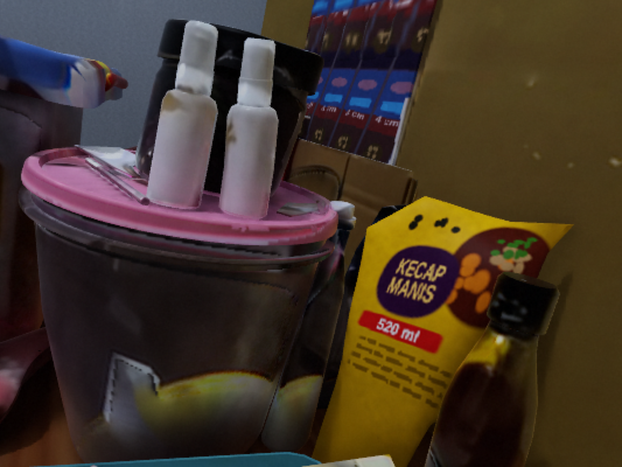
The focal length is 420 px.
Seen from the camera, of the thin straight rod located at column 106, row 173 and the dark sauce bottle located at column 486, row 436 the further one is the thin straight rod.
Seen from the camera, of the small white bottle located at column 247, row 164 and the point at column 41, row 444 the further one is the point at column 41, row 444.
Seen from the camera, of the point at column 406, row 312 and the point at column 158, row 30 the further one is the point at column 158, row 30.
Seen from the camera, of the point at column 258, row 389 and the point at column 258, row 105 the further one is the point at column 258, row 389.
